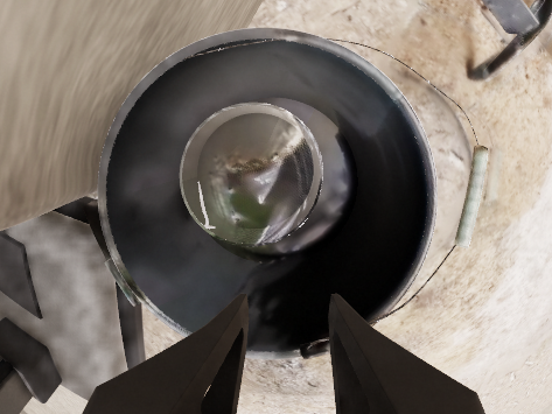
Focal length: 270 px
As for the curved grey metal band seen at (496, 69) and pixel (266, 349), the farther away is the curved grey metal band seen at (496, 69).
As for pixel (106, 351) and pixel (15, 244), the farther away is pixel (106, 351).
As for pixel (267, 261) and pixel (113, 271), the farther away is pixel (267, 261).
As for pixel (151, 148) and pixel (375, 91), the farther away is pixel (151, 148).
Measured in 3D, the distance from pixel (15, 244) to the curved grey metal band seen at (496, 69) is 801 millimeters.
